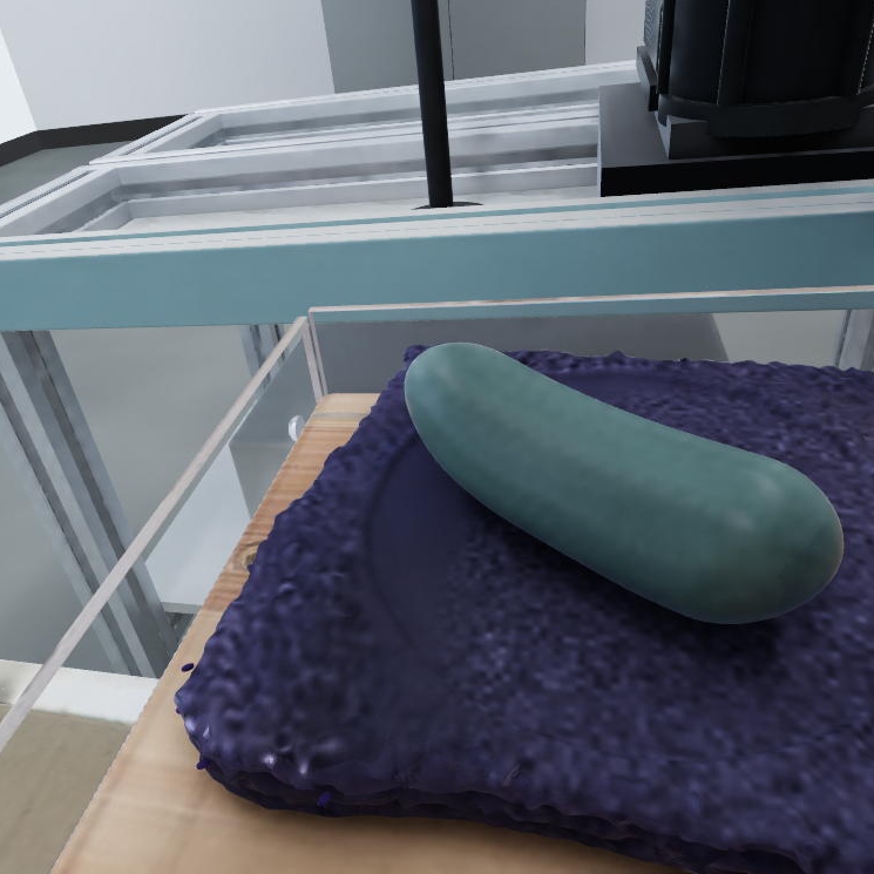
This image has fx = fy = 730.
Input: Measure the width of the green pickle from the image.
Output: 23 mm
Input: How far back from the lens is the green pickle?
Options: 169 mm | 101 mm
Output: 101 mm
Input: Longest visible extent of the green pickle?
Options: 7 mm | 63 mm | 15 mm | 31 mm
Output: 63 mm
